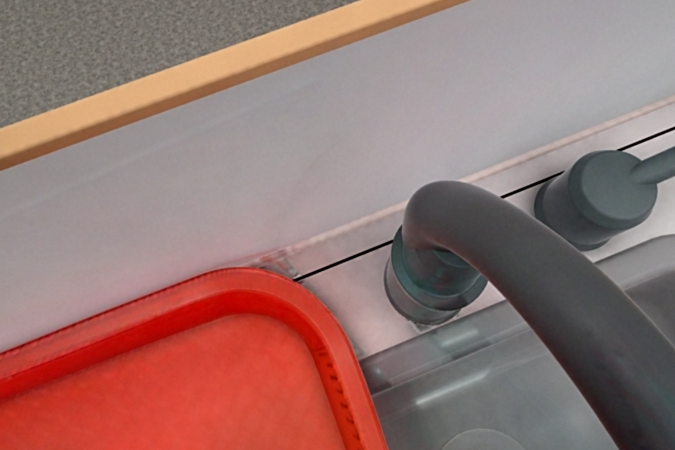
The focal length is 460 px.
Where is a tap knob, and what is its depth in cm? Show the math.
Pixel: (591, 219)
Edge pixels: (617, 150), (652, 210)
Size in pixels = sqrt((652 - 617)^2 + (210 - 150)^2) = 69 px
Real size ≈ 3.0 cm
Depth = focal length * real size / size in pixels = 460 * 3.0 / 69 = 20.0 cm
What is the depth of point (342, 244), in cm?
24.0
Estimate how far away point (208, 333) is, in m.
0.22
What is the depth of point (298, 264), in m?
0.24
